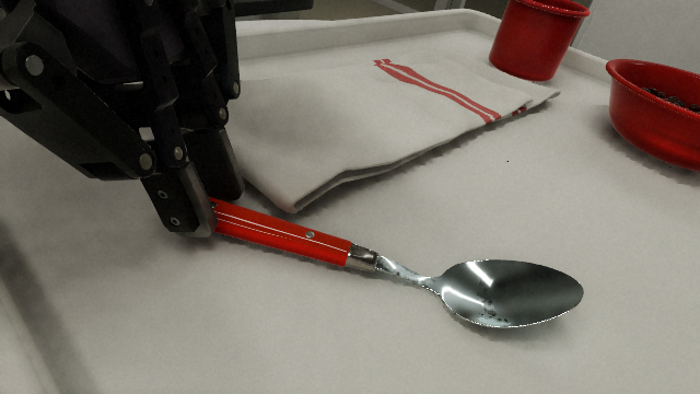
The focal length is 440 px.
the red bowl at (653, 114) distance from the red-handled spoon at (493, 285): 256 mm
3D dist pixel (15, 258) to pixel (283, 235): 112 mm
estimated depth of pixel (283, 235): 211 mm
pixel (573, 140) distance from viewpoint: 395 mm
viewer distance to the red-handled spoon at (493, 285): 218 mm
